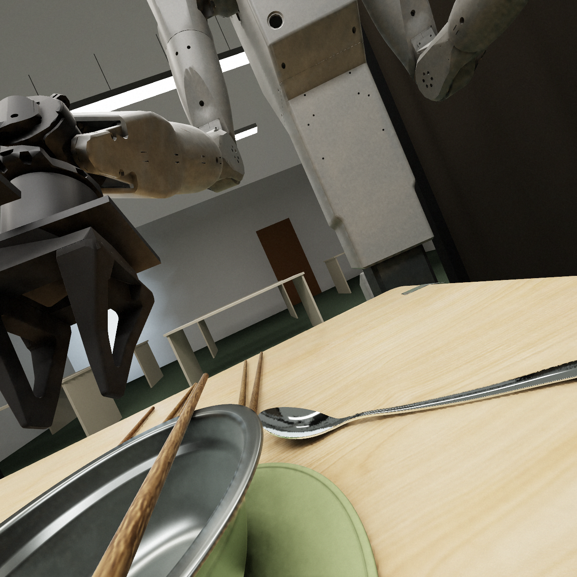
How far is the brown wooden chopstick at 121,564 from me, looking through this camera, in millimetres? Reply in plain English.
The estimated depth of the brown wooden chopstick at 121,564 from the camera is 66 mm.
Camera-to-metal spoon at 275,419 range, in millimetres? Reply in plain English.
The image puts the metal spoon at 275,419 at a depth of 203 mm.
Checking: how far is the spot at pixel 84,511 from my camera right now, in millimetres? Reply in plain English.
The camera sees the spot at pixel 84,511 at a depth of 142 mm.
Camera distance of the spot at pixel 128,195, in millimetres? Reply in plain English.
The distance between the lens and the spot at pixel 128,195 is 306 mm.
